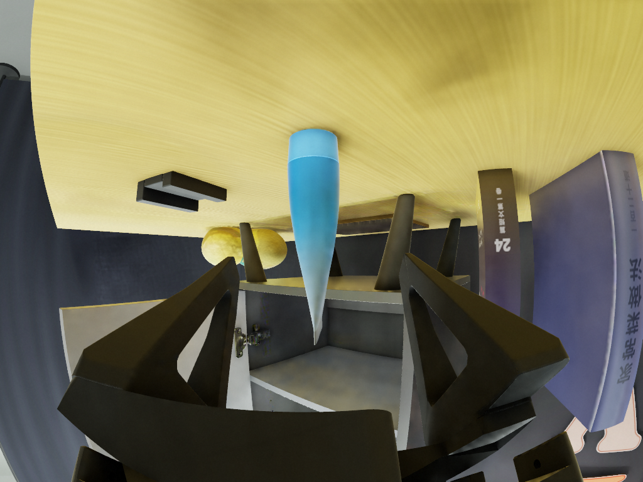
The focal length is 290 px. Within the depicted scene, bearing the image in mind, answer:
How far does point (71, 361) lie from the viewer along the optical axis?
8.55 inches

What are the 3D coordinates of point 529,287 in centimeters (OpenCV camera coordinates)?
(50.6, 11.3, 56.3)

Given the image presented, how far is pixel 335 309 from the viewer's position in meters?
0.75

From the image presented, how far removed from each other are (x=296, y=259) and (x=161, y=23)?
3.296ft

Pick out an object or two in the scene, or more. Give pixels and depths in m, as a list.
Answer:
- dark book (502, 194): 0.227 m
- black holder (151, 192): 0.252 m

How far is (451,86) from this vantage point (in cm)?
11.6

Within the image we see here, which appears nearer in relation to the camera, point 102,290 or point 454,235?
point 454,235

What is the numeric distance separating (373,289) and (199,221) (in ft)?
1.23

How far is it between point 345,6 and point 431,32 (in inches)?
1.35

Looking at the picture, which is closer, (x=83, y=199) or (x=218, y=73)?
(x=218, y=73)

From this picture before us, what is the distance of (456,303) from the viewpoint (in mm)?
73

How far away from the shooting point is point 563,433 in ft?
0.11

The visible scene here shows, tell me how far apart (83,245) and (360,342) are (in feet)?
3.73

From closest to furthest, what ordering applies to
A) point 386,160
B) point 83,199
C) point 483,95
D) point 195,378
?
point 195,378, point 483,95, point 386,160, point 83,199

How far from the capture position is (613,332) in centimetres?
13.5

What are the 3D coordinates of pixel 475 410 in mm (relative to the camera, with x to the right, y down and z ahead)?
(40, 44, 58)

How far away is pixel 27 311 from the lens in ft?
2.25

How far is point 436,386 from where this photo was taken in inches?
3.59
